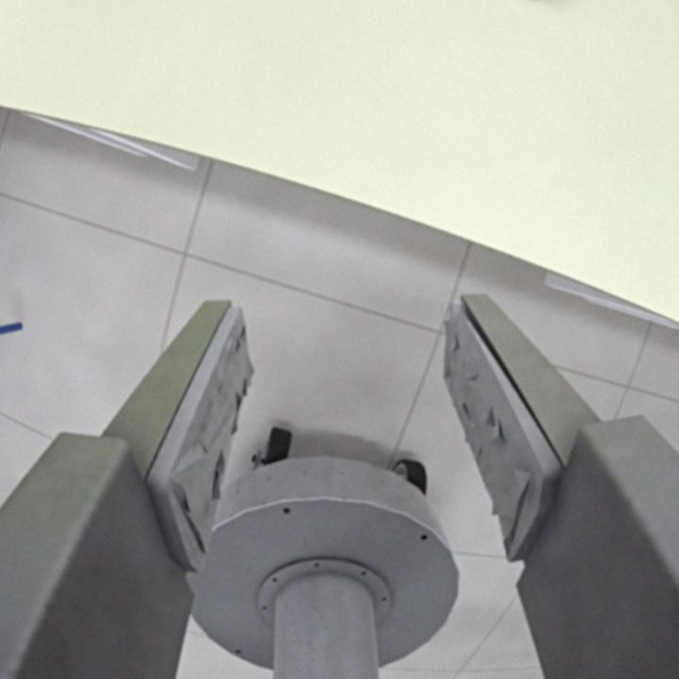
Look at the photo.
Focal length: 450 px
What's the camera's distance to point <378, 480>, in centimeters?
About 81.5 centimeters

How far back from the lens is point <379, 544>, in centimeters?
About 75.1 centimeters

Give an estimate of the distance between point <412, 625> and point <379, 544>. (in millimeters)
About 261 millimeters

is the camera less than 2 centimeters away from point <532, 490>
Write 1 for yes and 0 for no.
0

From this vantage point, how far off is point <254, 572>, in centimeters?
About 75.8 centimeters

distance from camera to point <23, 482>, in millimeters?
About 28 millimeters

